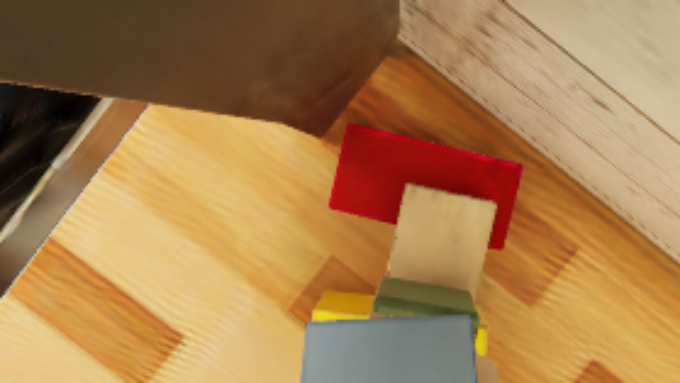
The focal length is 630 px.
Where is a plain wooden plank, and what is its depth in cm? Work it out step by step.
Location: (442, 228)
Endpoints: (394, 230), (487, 251)
Size in the image = sqrt((487 - 394)^2 + (251 - 230)^2) = 95 px
Physical size: about 2.9 cm
Depth = focal length * physical size / size in the image = 630 * 2.9 / 95 = 19.2 cm
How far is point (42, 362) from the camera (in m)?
0.240
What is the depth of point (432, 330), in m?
0.107
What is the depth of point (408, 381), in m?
0.102
